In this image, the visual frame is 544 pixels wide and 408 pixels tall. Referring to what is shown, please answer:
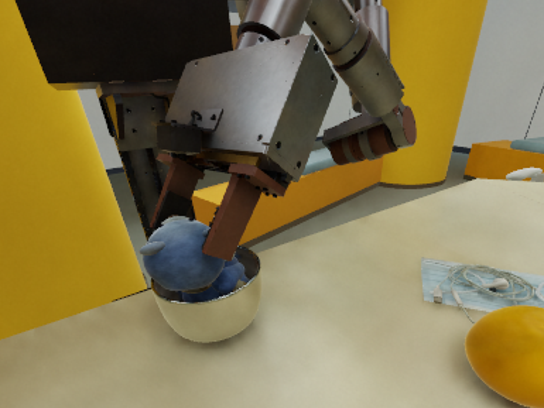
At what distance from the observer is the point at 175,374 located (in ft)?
0.736

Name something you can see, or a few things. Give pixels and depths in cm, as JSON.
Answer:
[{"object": "orange", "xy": [534, 348], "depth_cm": 16.6}, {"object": "bowl", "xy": [212, 326], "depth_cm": 23.3}, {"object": "white wired headphones", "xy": [505, 284], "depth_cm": 29.2}]

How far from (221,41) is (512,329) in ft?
1.832

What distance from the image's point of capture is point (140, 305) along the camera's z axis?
0.322 m

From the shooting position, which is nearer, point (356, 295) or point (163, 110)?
point (356, 295)

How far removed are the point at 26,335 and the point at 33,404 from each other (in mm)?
109

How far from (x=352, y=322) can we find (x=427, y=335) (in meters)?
0.071

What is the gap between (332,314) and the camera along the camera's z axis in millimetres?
286

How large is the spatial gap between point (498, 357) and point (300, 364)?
149 mm

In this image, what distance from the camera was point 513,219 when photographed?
0.482 metres

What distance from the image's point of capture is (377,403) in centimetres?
18.8

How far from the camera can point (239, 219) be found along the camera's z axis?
8.25 inches

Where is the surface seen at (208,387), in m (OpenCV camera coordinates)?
(-0.054, 0.160, 0.210)

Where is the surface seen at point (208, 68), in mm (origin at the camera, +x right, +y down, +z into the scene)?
(-54, -108, 261)

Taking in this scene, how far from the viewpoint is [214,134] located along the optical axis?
22.2cm

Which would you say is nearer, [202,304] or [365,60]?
[202,304]

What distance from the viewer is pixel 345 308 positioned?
0.293m

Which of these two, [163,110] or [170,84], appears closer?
[170,84]
